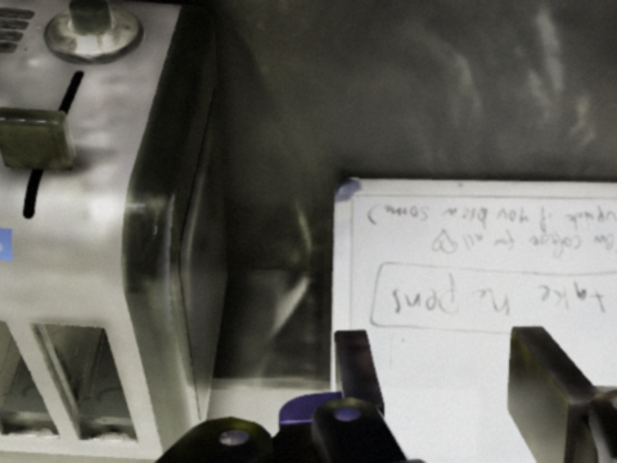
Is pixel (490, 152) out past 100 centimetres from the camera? No.
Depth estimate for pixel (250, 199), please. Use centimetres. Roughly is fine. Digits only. 55
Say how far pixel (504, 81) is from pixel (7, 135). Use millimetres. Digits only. 299
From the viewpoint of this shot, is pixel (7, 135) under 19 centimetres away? No.
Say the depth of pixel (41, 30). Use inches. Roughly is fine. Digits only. 16
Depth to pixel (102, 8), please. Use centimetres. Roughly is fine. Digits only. 38
